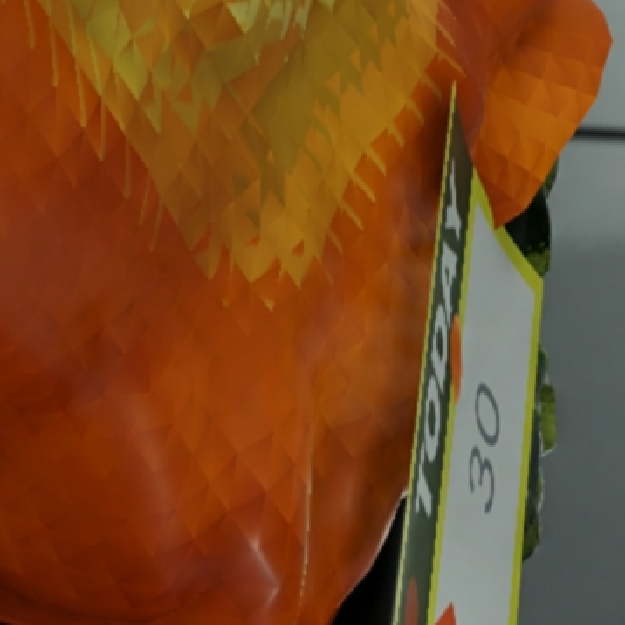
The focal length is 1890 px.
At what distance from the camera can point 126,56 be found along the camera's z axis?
0.712 feet

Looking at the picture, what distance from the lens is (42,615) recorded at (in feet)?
0.826

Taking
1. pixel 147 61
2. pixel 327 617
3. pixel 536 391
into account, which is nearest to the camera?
pixel 147 61

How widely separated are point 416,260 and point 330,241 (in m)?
0.017

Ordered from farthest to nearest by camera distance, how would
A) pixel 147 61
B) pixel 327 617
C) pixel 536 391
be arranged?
pixel 536 391 → pixel 327 617 → pixel 147 61

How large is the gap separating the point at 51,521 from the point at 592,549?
58.1cm

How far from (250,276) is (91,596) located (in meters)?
0.045

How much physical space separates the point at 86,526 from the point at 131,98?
55mm

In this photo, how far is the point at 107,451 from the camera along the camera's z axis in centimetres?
23.1

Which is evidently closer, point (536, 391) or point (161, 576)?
point (161, 576)

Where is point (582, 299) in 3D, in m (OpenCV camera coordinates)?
(0.124, -0.006, 0.871)

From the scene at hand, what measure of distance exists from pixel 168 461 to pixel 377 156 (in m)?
0.054

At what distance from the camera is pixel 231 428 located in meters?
0.237

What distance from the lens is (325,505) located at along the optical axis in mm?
252

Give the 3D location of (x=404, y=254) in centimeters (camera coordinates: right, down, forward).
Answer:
(1.2, -0.8, 25.7)

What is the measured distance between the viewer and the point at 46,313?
21.6cm

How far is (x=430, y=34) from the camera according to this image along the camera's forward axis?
26.6 centimetres

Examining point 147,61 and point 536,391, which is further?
point 536,391

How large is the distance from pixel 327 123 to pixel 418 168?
0.061 ft

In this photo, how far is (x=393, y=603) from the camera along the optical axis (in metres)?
0.256

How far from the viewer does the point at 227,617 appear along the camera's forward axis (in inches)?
9.48

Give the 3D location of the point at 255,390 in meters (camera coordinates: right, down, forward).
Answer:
(-0.007, 0.010, 0.238)
